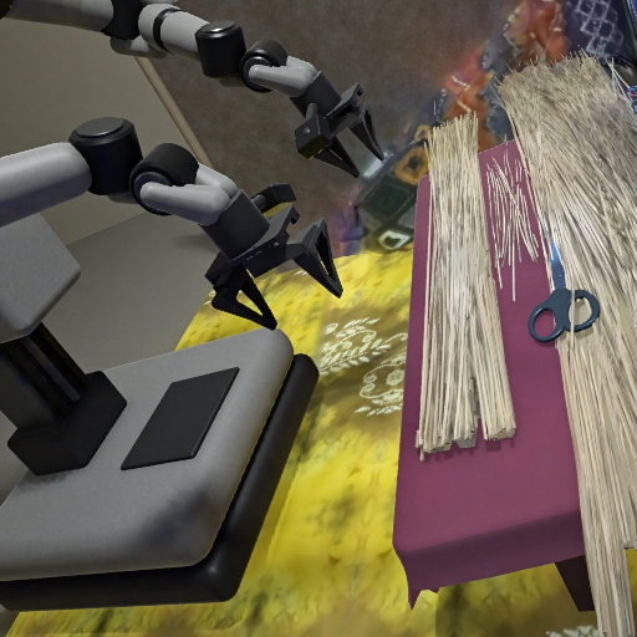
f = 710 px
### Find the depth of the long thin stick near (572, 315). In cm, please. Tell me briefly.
Close to 73.4 centimetres.

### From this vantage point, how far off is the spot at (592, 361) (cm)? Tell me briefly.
Close to 69.3 centimetres.

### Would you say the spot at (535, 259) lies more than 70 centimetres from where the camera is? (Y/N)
Y

